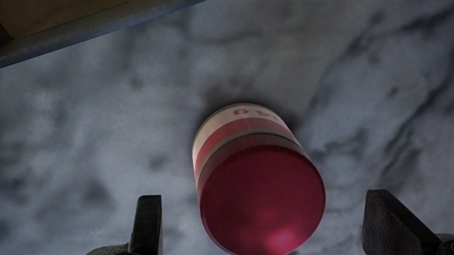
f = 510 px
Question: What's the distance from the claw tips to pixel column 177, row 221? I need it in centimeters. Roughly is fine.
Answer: approx. 7 centimetres

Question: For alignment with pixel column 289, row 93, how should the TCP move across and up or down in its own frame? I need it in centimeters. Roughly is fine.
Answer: 2 centimetres right and 3 centimetres up

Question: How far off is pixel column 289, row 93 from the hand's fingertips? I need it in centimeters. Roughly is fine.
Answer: approx. 7 centimetres

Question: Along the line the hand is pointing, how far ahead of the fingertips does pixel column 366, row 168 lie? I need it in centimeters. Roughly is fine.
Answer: approx. 6 centimetres

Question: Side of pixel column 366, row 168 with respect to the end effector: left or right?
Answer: right

